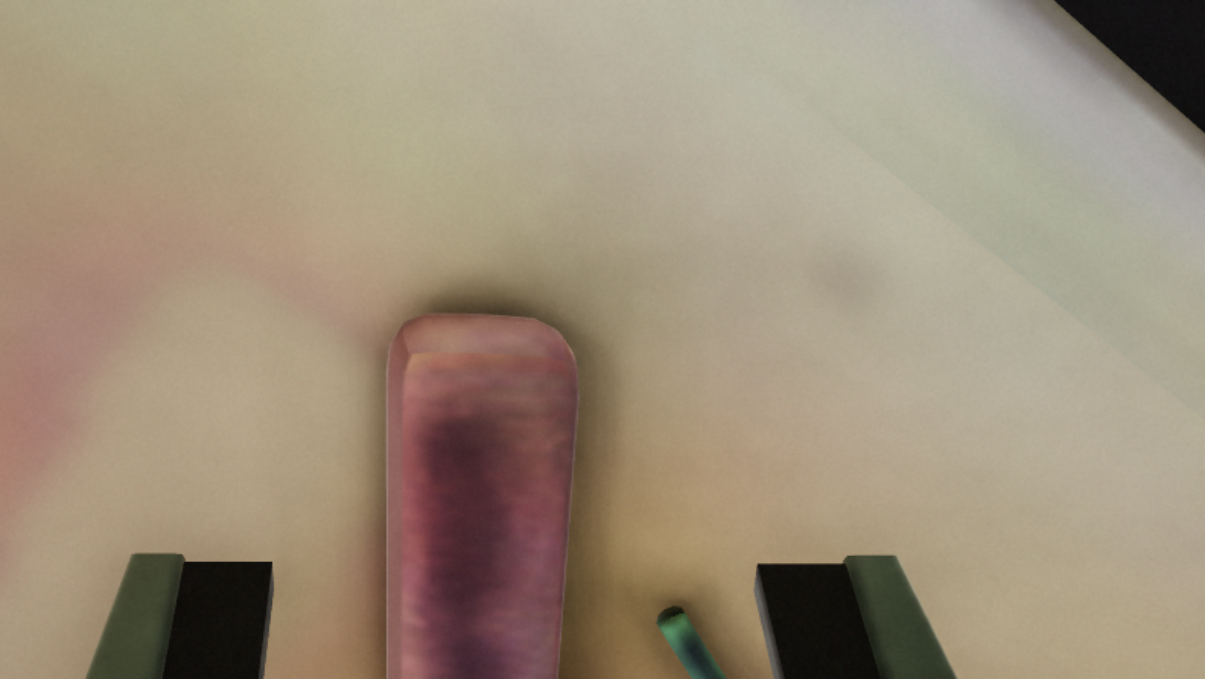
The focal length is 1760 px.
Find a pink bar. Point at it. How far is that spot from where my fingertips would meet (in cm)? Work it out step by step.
Where the fingertips would meet: at (511, 646), depth: about 15.6 cm
Pink bar: at (483, 472), depth: about 17.0 cm
Ahead = object depth - fingertip depth = 17.0 - 15.6 = 1.4 cm
Right of the fingertips: about -0.2 cm
Down from the fingertips: about -1.5 cm
Total distance = sqrt(ahead^2 + right^2 + down^2) = sqrt(1.4^2 + (-0.2)^2 + (-1.5)^2) = 2.1 cm
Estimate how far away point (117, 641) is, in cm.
13.9
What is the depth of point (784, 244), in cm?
16.7
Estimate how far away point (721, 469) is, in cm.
18.2
